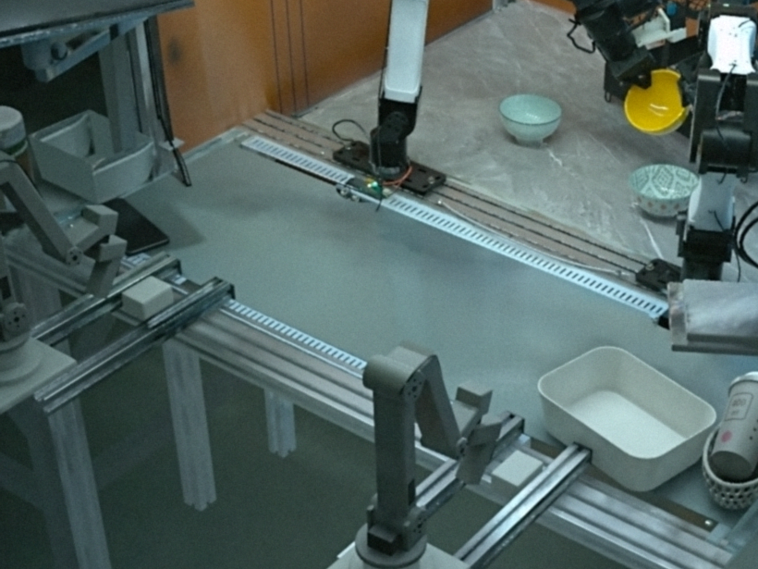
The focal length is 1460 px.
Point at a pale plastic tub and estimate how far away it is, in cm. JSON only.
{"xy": [643, 409], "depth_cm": 203.8}
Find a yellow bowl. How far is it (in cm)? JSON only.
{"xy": [648, 110], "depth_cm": 247.7}
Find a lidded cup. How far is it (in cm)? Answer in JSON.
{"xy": [751, 408], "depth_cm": 187.8}
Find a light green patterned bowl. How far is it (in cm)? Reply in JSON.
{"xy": [654, 191], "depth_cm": 248.2}
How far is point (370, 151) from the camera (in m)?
2.476
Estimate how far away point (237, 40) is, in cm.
252.9
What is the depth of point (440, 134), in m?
2.627
